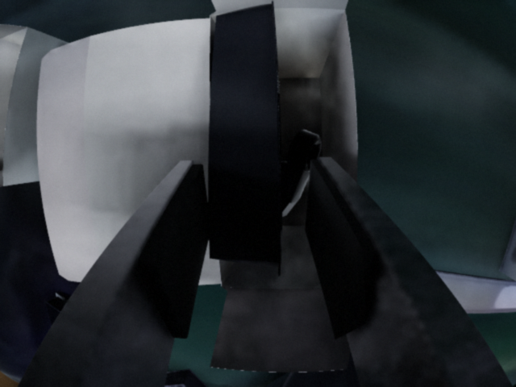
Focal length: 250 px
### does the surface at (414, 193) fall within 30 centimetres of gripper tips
yes

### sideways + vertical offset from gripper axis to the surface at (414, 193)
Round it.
12 centimetres right / 4 centimetres down

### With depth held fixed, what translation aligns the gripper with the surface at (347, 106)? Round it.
3 centimetres right / 2 centimetres up

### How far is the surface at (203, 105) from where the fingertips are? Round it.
~3 centimetres

